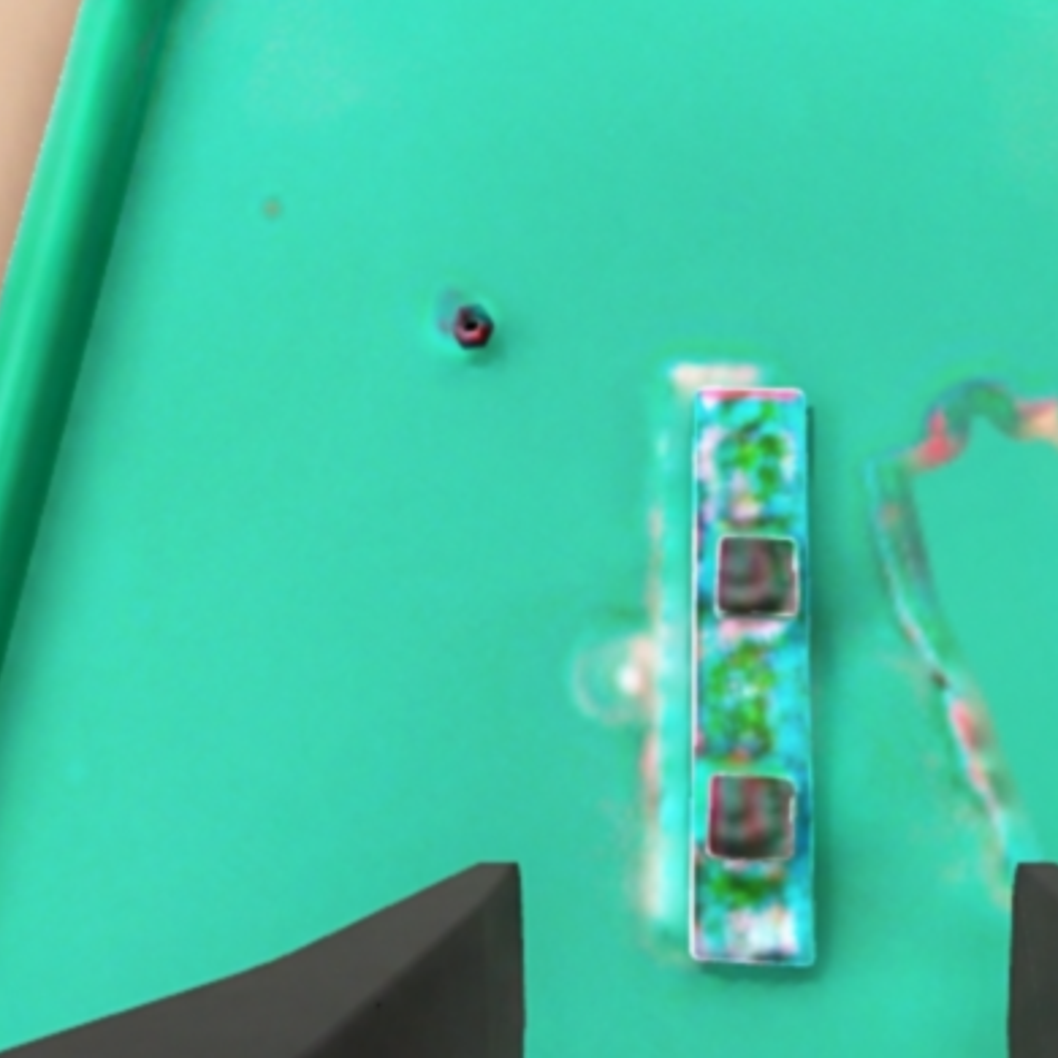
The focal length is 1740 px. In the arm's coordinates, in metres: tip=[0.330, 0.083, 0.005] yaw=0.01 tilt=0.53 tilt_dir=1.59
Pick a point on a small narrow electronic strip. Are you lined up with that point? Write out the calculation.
Small narrow electronic strip: pixel (752, 872)
Where the gripper would land: (756, 934)
Offset right in the image ≈ 0.000 m
Offset up in the image ≈ 0.006 m
Image right, in the arm's axes = (cos(yaw), sin(yaw)) = (cos(0.01), sin(0.01)) = (1.000, 0.010)
Image up, in the arm's axes = (-sin(yaw), cos(yaw)) = (-0.010, 1.000)
Move = offset right · image right + offset up · image up = 0.000 · (1.000, 0.010) + 0.006 · (-0.010, 1.000) = (0.000, 0.006) m
New position = tip + move = (0.330, 0.083) + (0.000, 0.006) = (0.330, 0.089) m
Length of the move = √(0.000² + 0.006²) = 0.006 m
Lined up (within 0.02 m)? 0.006 < 0.02, so yes
